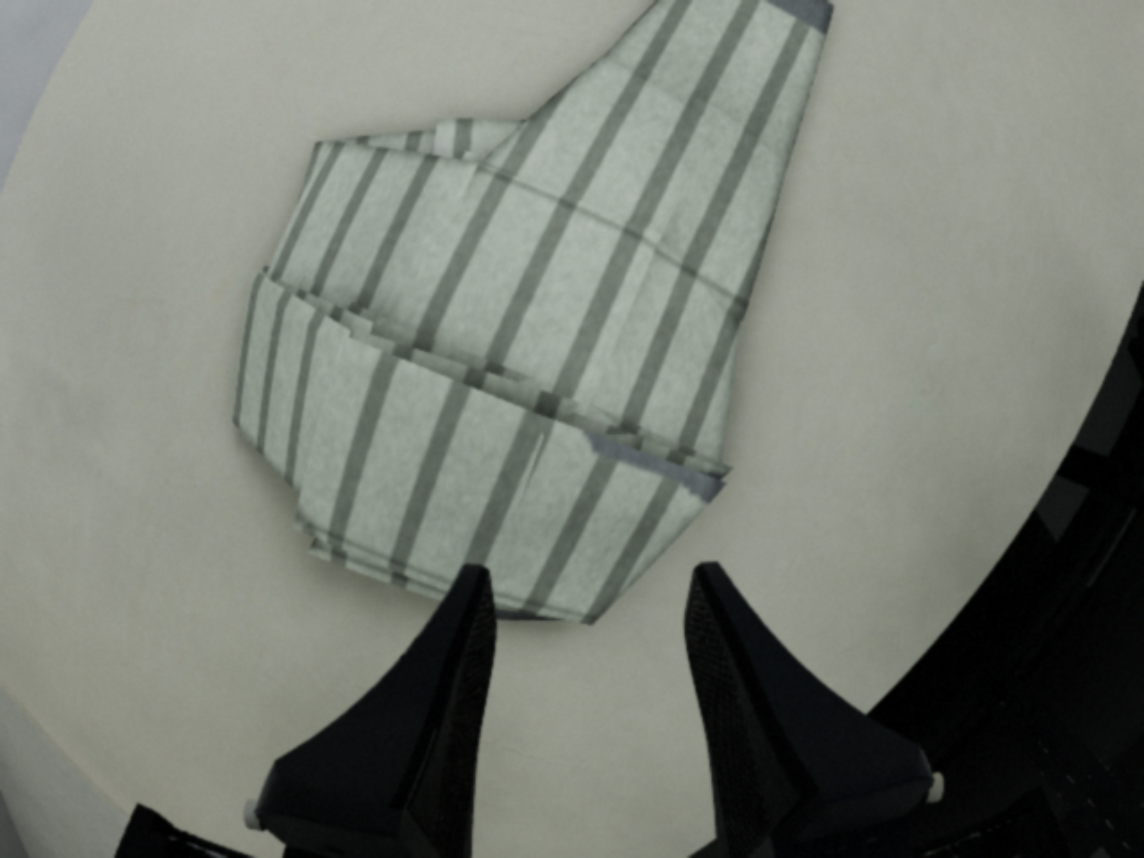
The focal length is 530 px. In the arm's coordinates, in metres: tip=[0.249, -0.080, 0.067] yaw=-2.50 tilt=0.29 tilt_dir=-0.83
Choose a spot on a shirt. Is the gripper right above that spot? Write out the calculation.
Shirt: pixel (451, 292)
Spot straight below the gripper: (591, 502)
Error right in the image ≈ -0.049 m
Error up in the image ≈ 0.074 m
Image right, in the arm's axes = (cos(yaw), sin(yaw)) = (cos(-2.50), sin(-2.50)) = (-0.801, -0.598)
Image up, in the arm's axes = (-sin(yaw), cos(yaw)) = (0.598, -0.801)
Move = error right × image right + error up × image up = -0.049 × (-0.801, -0.598) + 0.074 × (0.598, -0.801) = (0.084, -0.030) m
Goal = tip + move = (0.249, -0.080) + (0.084, -0.030) = (0.333, -0.110) m
Length of the move = √(0.084² + (-0.030)²) = 0.089 m
Lined up (within 0.02 m)? 0.089 ≥ 0.02, so no
